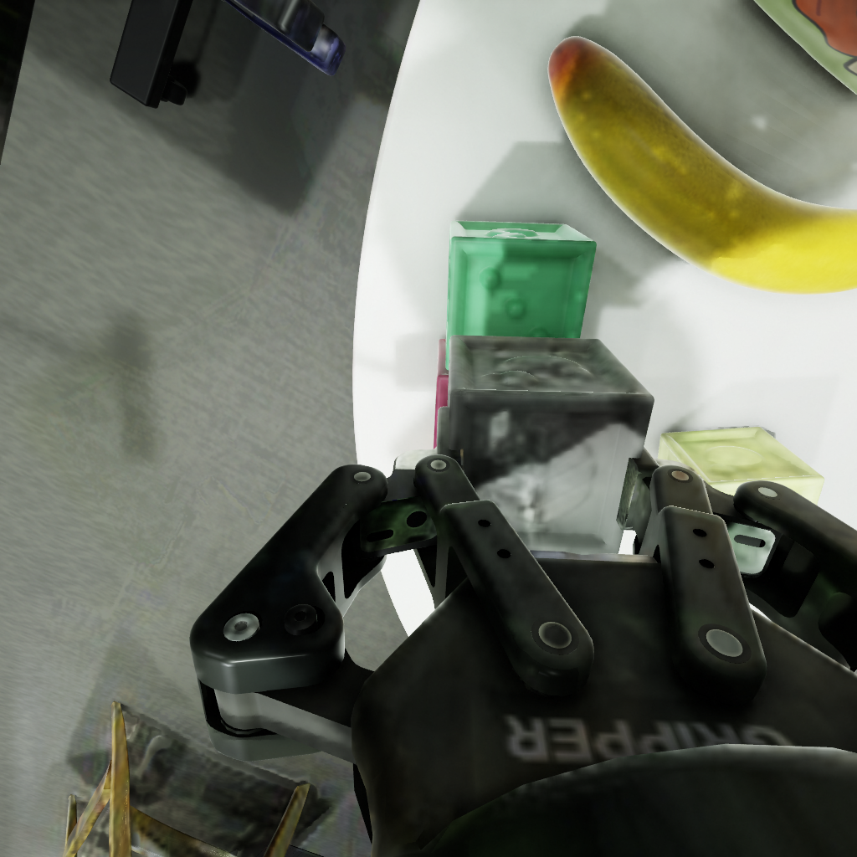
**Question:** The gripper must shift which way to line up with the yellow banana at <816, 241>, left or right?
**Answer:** The yellow banana at <816, 241>? right.

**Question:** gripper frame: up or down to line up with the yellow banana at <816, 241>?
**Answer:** Move the gripper up.

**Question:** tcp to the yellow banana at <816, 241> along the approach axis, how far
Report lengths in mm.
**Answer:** Close to 59 mm.

